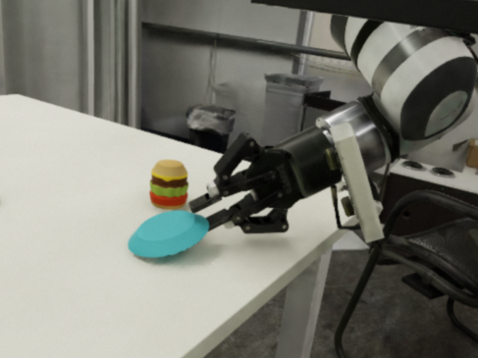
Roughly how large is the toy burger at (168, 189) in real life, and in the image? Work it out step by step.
Real span ≈ 6.9 cm
Edges: (168, 159), (168, 209)
Span in pixels = 209 − 159 = 50 px
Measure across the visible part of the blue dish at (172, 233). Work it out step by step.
Real span ≈ 9.6 cm
Edges: (127, 243), (209, 223)
Span in pixels = √((209 − 127)² + (243 − 223)²) = 84 px
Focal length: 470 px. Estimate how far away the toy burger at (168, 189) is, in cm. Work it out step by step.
Distance from the camera = focal length × real span ÷ span in pixels = 470 × 6.9 ÷ 50 = 64.9 cm
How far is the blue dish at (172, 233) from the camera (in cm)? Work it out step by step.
Distance from the camera = focal length × real span ÷ span in pixels = 470 × 9.6 ÷ 84 = 53.7 cm
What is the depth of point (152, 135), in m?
0.992
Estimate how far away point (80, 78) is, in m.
2.084
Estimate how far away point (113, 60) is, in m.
2.164
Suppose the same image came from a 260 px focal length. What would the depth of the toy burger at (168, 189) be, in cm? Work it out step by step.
Distance from the camera = focal length × real span ÷ span in pixels = 260 × 6.9 ÷ 50 = 35.9 cm
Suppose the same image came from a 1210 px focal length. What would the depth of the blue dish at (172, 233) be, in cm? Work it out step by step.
Distance from the camera = focal length × real span ÷ span in pixels = 1210 × 9.6 ÷ 84 = 138.3 cm
